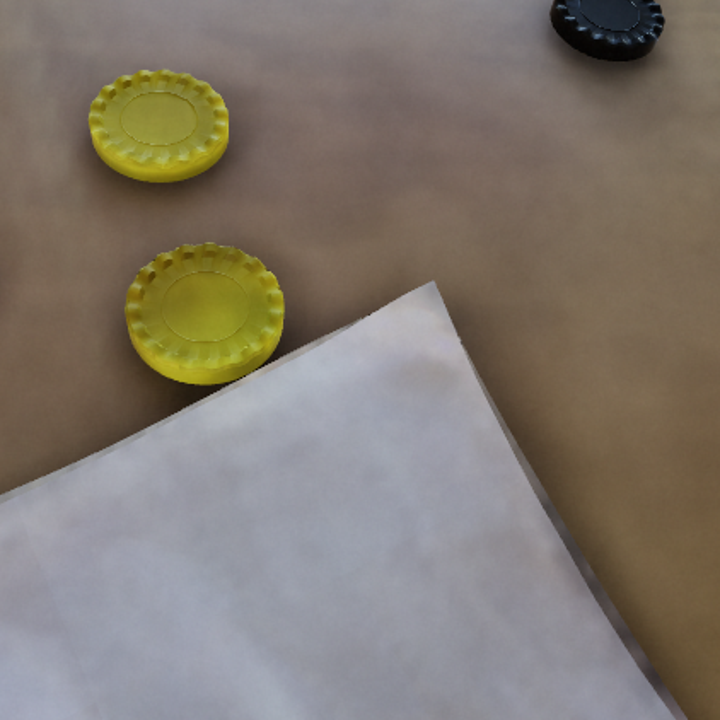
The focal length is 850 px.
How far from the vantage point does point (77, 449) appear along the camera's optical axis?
6.16 inches

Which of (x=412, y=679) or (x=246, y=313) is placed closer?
(x=412, y=679)

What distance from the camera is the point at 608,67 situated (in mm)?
232

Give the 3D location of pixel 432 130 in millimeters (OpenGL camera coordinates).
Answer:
(18, 57, -211)

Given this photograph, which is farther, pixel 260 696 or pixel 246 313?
pixel 246 313

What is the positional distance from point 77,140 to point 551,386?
0.396 ft

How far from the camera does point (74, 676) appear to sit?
0.124 m

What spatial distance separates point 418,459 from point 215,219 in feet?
0.246

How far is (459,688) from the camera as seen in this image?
0.441ft

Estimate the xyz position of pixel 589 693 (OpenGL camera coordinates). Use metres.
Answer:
(0.038, -0.055, -0.138)

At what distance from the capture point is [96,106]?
19.3 centimetres

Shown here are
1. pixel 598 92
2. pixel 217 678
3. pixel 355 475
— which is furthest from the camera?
pixel 598 92

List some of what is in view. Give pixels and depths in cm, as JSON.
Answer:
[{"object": "yellow disc", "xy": [185, 333], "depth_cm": 16.6}, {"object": "black disc", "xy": [579, 11], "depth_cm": 23.5}]

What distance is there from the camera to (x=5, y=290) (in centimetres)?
17.2

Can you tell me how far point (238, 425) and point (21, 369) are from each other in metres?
0.047

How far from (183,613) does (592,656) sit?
0.068m

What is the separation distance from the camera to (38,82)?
0.204m

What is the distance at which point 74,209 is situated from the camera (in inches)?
7.30
